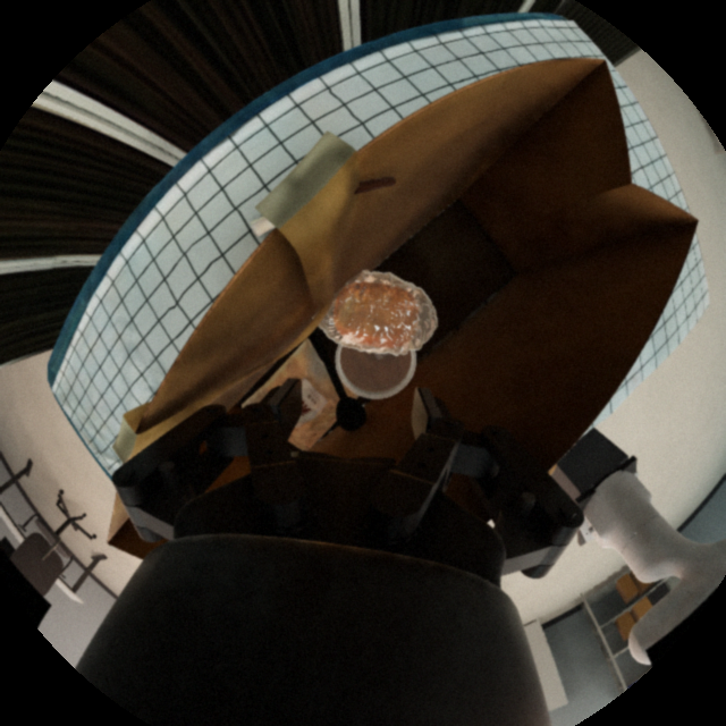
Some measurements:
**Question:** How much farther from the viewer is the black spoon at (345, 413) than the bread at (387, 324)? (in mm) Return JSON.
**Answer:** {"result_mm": 77}

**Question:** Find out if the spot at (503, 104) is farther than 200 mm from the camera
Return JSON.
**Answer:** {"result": false}

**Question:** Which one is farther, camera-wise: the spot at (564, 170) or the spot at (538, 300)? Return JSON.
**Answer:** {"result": "spot at (538, 300)"}

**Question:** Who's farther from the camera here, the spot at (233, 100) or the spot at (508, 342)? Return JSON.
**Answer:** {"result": "spot at (233, 100)"}

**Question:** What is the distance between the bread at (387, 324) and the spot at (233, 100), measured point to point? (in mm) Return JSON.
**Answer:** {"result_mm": 649}

